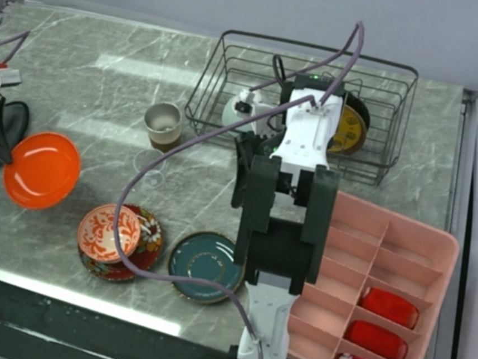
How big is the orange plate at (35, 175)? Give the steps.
Real size ≈ 15.2 cm
Edges: (12, 200), (71, 141)
Apparent size = √((71 − 12)² + (200 − 141)²) = 83 px
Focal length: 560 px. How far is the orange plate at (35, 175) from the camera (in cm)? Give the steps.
Depth = focal length × real size / apparent size = 560 × 15.2 / 83 = 102.6 cm
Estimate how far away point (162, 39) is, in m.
1.345
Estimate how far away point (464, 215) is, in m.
1.090
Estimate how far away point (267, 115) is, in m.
0.662
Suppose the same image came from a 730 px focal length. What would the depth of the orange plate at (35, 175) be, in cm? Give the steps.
Depth = focal length × real size / apparent size = 730 × 15.2 / 83 = 133.7 cm
